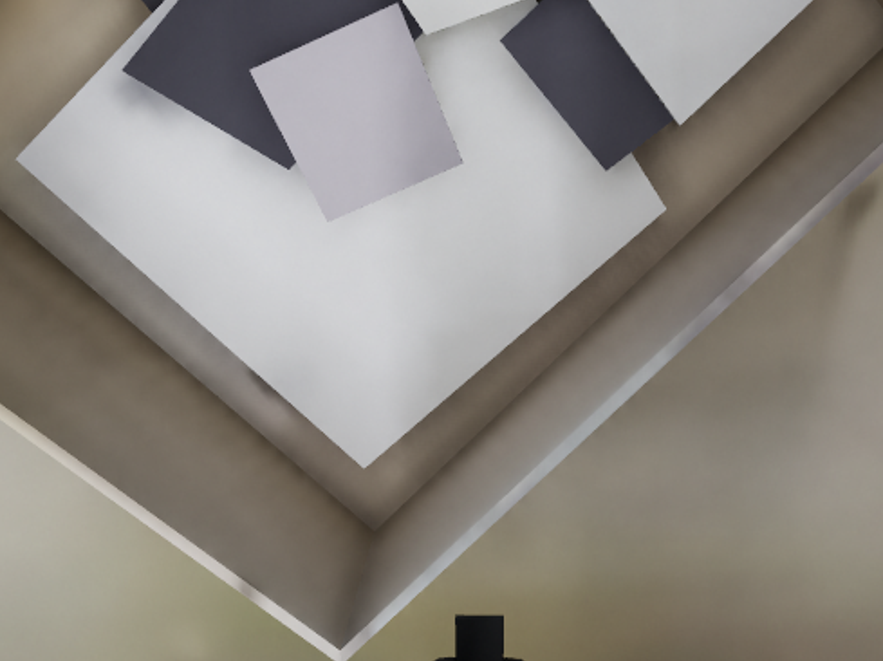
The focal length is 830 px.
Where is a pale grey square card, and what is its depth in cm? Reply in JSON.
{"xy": [333, 121], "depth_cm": 20.1}
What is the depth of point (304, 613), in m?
0.19
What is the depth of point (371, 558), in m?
0.24
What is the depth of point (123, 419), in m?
0.20
